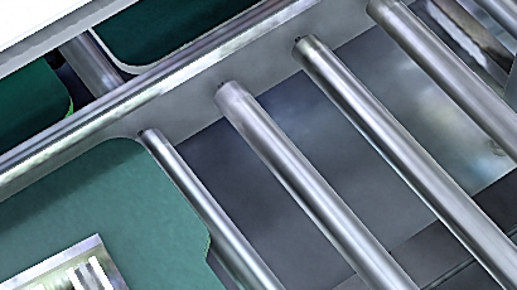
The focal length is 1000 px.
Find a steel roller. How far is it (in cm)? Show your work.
Position in the image: (445, 199)
Endpoints: (417, 195), (444, 170)
Size in the image = sqrt((444 - 417)**2 + (195 - 170)**2) = 37 px
True size ~ 3.9 cm
Distance = focal length * true size / size in the image = 1000 * 3.9 / 37 = 105.4 cm
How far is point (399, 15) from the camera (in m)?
1.185
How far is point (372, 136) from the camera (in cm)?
112.4
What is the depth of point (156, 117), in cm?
116.0
